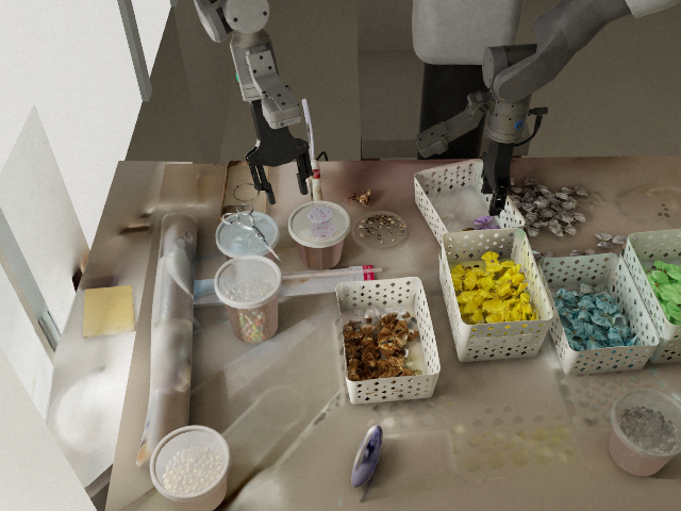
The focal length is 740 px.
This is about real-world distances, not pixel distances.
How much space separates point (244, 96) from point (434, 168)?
0.415 metres

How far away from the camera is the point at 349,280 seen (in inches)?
47.94

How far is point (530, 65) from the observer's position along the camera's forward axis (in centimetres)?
98.8

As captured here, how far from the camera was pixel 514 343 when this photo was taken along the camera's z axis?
1.074 metres

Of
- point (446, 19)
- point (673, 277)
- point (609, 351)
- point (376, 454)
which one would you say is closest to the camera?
point (376, 454)

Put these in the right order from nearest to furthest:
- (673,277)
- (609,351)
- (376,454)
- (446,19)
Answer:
(376,454), (609,351), (673,277), (446,19)

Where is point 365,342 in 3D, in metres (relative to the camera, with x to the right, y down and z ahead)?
(0.038, 0.130, 1.116)

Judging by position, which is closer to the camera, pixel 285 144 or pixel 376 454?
pixel 376 454

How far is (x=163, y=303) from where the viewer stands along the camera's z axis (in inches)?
44.78

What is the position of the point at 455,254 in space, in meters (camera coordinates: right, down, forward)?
(0.185, -0.001, 1.189)

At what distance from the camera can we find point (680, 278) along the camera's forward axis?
113.5cm

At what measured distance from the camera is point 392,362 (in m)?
1.082

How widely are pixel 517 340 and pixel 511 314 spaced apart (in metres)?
0.046

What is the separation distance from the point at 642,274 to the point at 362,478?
0.511 m

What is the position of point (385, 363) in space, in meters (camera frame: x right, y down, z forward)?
(0.066, 0.158, 1.088)

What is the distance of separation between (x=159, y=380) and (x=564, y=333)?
57.8cm

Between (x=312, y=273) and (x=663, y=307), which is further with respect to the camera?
(x=312, y=273)

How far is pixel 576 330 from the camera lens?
1120 mm

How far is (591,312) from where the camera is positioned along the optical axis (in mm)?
1144

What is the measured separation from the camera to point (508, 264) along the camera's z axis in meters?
1.160

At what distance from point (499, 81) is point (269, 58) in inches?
12.28

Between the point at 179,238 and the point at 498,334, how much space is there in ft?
1.777

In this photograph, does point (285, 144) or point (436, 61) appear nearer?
point (285, 144)
